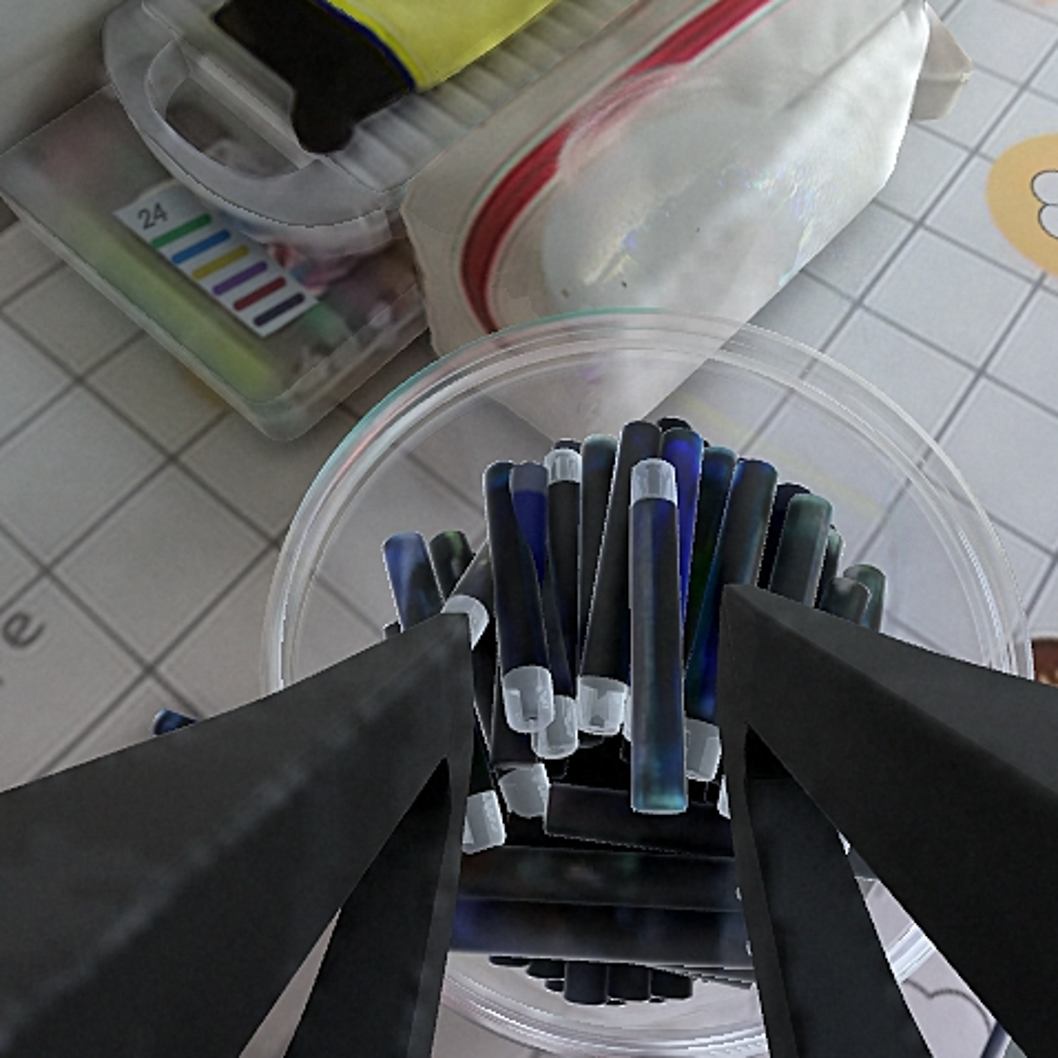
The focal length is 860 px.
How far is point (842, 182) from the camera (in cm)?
29.4
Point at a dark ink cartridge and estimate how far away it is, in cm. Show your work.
Pixel: (649, 709)
Opposite edges: (659, 460), (659, 813)
Apparent size = 813 - 460 = 353 px
Real size ~ 5.1 cm
Depth = focal length * real size / apparent size = 860 * 5.1 / 353 = 12.4 cm
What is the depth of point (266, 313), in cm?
27.8
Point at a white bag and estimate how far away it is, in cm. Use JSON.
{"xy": [727, 136], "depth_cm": 24.5}
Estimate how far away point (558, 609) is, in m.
0.14
